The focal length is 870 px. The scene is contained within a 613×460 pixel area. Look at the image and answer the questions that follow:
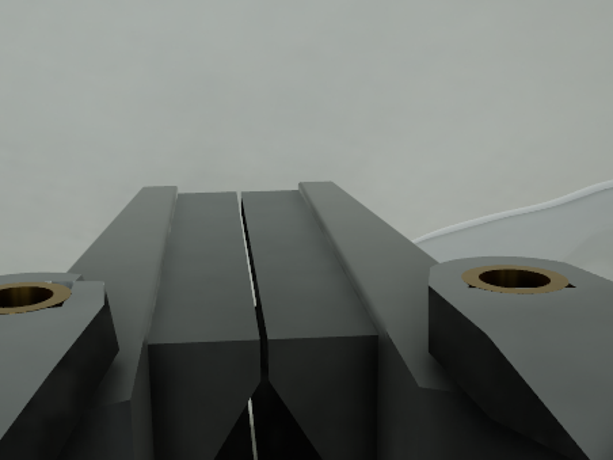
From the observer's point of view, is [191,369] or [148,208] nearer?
[191,369]

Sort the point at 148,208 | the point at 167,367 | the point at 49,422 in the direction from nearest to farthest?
the point at 49,422 → the point at 167,367 → the point at 148,208

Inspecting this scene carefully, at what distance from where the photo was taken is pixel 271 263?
7.7 cm

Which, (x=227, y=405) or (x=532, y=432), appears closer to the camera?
(x=532, y=432)

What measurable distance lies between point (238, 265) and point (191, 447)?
21 millimetres

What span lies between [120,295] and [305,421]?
1.7 centimetres

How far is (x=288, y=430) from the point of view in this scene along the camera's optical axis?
76 mm

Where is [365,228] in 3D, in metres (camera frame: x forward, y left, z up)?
(0.087, -0.006, 0.000)

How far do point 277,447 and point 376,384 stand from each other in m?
0.02

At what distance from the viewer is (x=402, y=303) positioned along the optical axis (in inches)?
2.49

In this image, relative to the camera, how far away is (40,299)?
5.0cm

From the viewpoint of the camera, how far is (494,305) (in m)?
0.05

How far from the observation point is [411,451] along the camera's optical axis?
0.164 feet

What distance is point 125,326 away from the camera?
0.06 metres

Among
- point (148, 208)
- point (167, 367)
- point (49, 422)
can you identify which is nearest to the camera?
point (49, 422)

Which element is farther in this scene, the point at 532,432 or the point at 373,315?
the point at 373,315

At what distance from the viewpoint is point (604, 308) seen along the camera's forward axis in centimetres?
4.6

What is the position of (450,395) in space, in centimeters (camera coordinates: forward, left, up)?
(4.7, -0.8, -0.9)

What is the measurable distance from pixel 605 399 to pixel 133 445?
0.02 metres

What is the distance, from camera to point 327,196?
104 mm

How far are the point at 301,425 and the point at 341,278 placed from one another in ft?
0.05

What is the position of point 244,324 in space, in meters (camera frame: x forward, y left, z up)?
(0.061, 0.004, -0.007)
